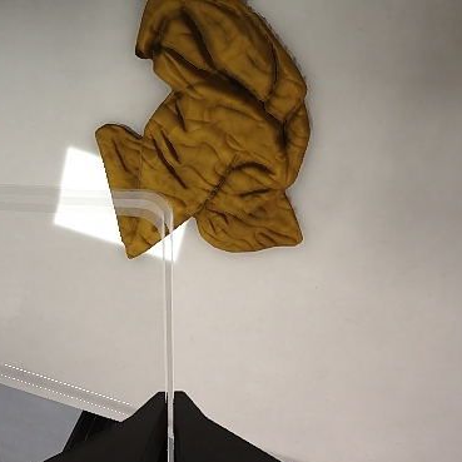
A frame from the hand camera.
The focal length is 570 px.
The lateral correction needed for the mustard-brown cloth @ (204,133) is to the right.
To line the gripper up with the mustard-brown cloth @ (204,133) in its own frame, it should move 15 mm right and 58 mm up.
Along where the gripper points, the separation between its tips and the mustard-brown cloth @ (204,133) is 188 mm.
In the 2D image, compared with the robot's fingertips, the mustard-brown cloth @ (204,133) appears higher.
